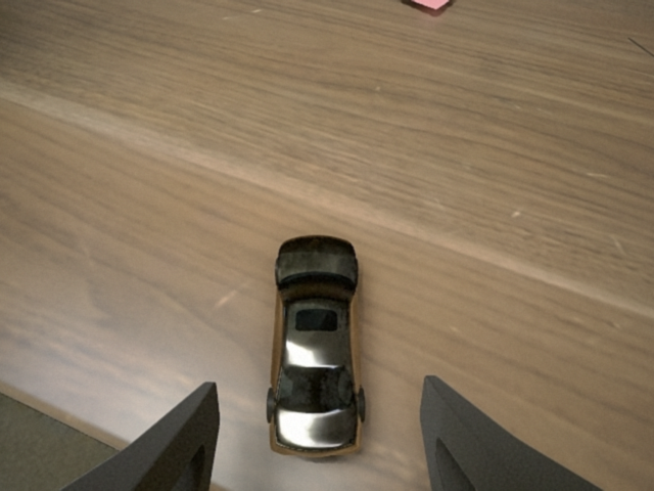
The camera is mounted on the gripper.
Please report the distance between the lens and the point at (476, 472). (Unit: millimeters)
75 mm or so.
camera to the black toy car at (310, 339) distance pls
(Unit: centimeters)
The camera is 12.6 cm from the black toy car at (310, 339).
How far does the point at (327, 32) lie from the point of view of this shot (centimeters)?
24.1 cm or so.
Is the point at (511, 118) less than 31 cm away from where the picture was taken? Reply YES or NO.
YES
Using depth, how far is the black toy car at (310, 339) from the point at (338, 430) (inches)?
Looks like 1.0 in.
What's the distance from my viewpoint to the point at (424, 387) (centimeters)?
About 10.8 cm from the camera.
